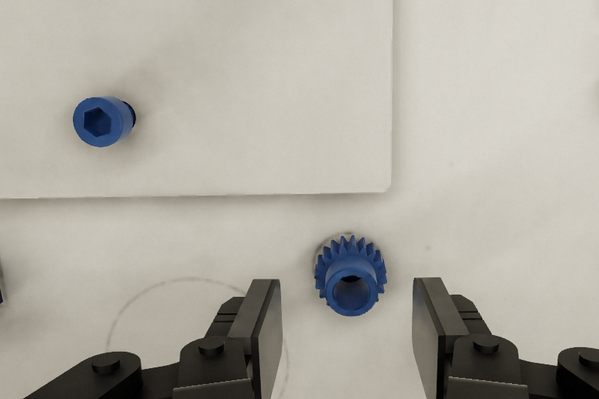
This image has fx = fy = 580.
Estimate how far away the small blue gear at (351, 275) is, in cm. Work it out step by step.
True span ≈ 2.2 cm
Edges: (315, 279), (386, 273)
Apparent span = √((386 - 315)² + (279 - 273)²) = 71 px
Distance from the camera = focal length × true span / apparent span = 580 × 2.2 / 71 = 18.0 cm
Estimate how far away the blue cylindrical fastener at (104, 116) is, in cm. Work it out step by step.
True span ≈ 1.3 cm
Edges: (104, 95), (104, 147)
Apparent span = 147 - 95 = 52 px
Distance from the camera = focal length × true span / apparent span = 580 × 1.3 / 52 = 14.5 cm
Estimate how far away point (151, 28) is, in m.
0.153
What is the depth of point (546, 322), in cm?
19.1
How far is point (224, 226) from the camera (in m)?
0.182
